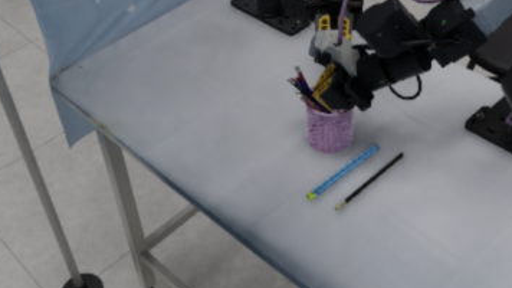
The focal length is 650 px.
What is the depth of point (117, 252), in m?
1.91
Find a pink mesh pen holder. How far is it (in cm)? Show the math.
Pixel: (324, 141)
Opposite edges: (306, 128), (352, 131)
Apparent span = √((352 - 306)² + (131 - 128)²) = 46 px
Physical span ≈ 7.8 cm
Depth = focal length · physical span / apparent span = 650 · 7.8 / 46 = 110.2 cm
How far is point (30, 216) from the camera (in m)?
2.04
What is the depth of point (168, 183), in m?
1.12
